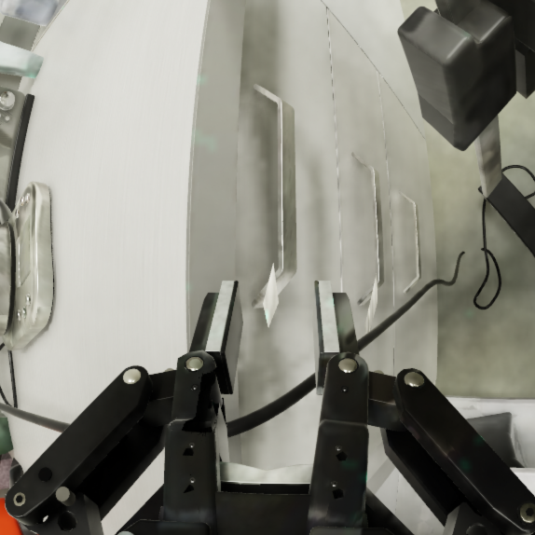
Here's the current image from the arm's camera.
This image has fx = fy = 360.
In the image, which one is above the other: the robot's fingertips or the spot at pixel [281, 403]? the robot's fingertips
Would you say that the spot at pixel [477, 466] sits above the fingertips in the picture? no
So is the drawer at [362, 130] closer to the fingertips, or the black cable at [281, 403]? the black cable
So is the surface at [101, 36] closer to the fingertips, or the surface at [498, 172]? the surface at [498, 172]
